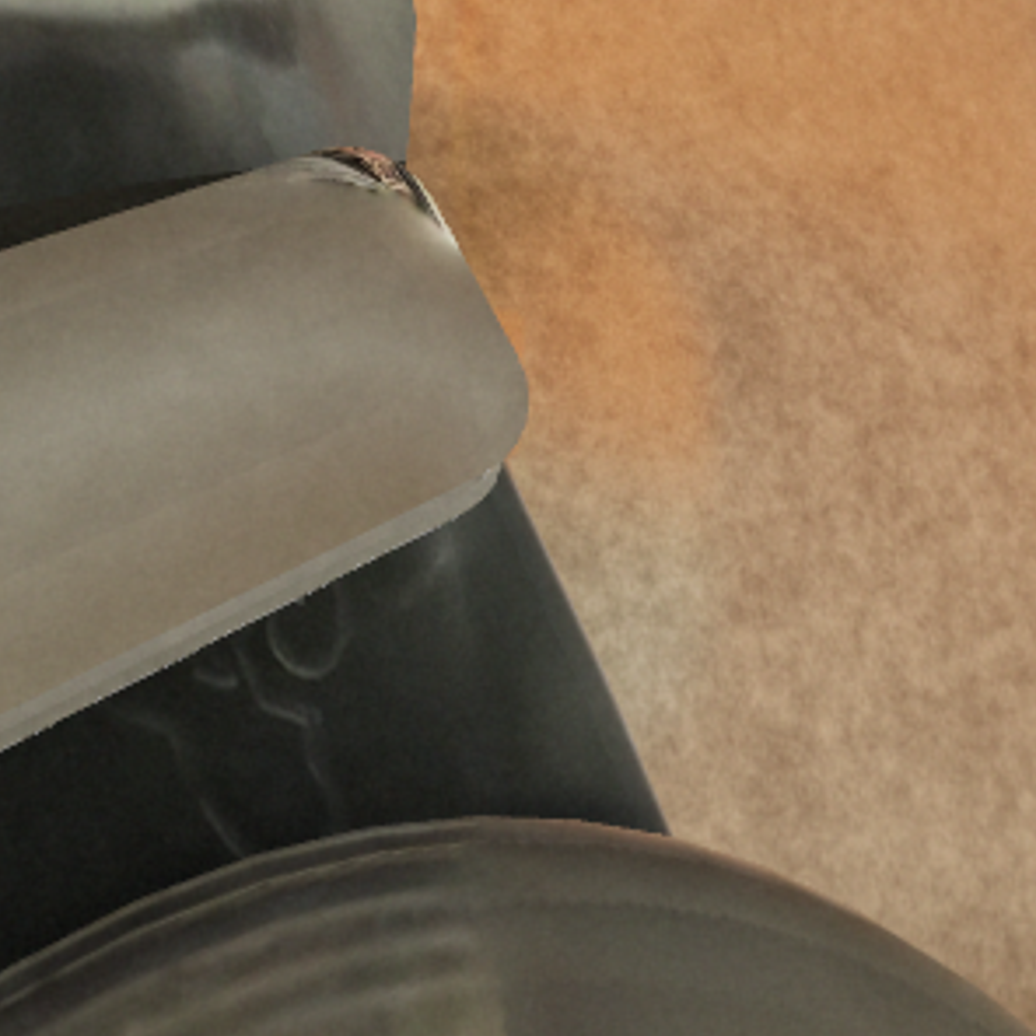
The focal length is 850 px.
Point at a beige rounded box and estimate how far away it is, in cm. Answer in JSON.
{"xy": [12, 502], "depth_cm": 17.9}
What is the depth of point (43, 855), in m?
0.269
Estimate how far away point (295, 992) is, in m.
0.197
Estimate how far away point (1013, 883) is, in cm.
129.6
